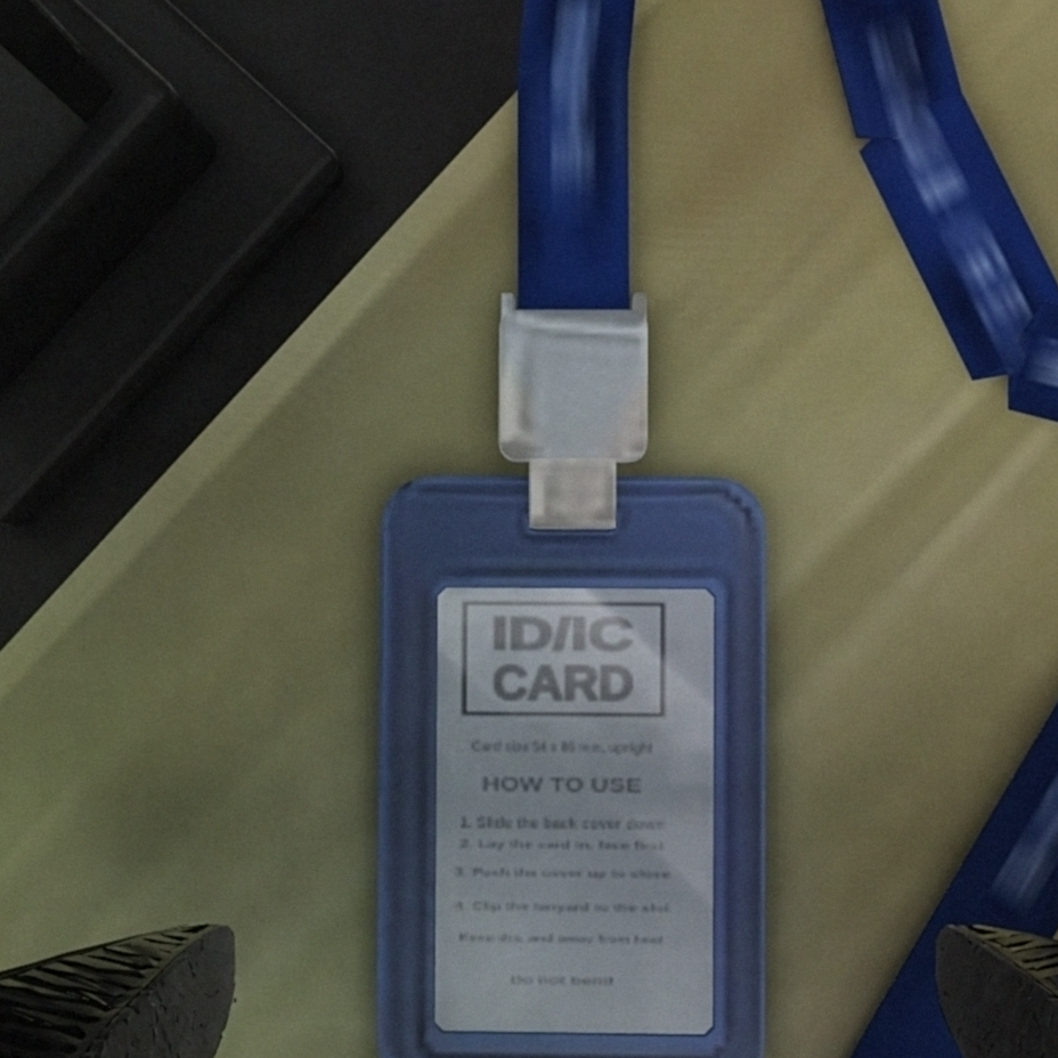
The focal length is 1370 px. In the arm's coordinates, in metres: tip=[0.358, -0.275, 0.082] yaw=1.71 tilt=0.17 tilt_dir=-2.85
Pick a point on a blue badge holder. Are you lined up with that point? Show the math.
Blue badge holder: pixel (558, 658)
Going straight down, the gripper lands at: (580, 845)
Gap right in the image ≈ -0.003 m
Gap up in the image ≈ 0.033 m
Image right, in the arm's axes = (cos(yaw), sin(yaw)) = (cos(1.71), sin(1.71)) = (-0.139, 0.990)
Image up, in the arm's axes = (-sin(yaw), cos(yaw)) = (-0.990, -0.139)
Move = gap right * image right + gap up * image up = -0.003 * (-0.139, 0.990) + 0.033 * (-0.990, -0.139) = (-0.032, -0.008) m
Goal = tip + move = (0.358, -0.275) + (-0.032, -0.008) = (0.326, -0.283) m
Length of the move = sqrt((-0.032)^2 + (-0.008)^2) = 0.033 m
Lined up (within 0.02 m)? 0.033 >= 0.02, so no
